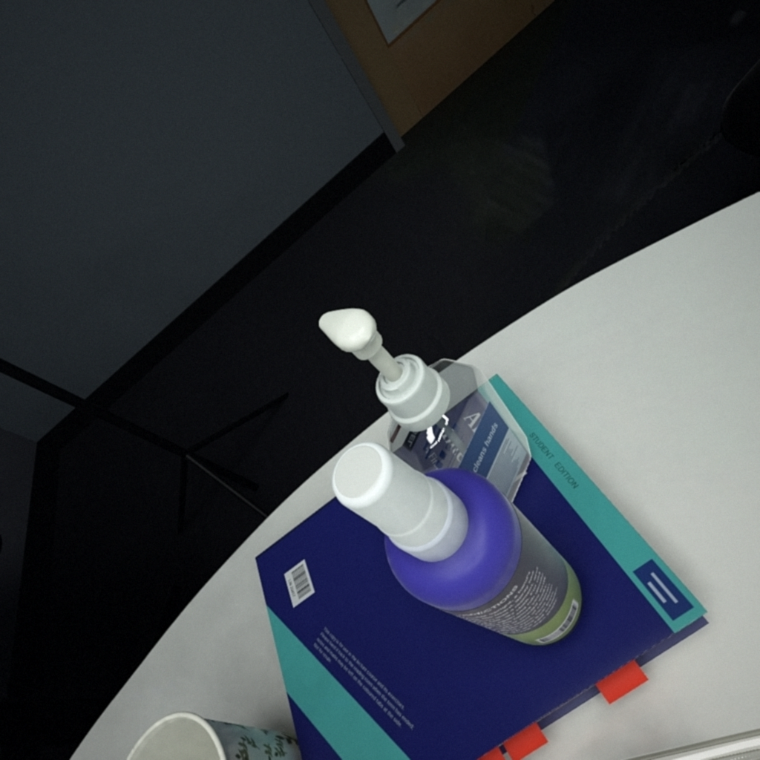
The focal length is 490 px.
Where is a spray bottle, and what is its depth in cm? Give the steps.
Pixel: (530, 590)
Edges: (457, 615), (523, 515)
Span in pixels = √((523 − 457)² + (615 − 515)²) = 120 px
Physical span ≈ 4.3 cm
Distance from the camera = focal length × physical span / span in pixels = 490 × 4.3 / 120 = 17.6 cm
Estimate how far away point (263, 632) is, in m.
0.401
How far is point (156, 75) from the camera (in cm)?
158.7
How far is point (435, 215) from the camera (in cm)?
172.2
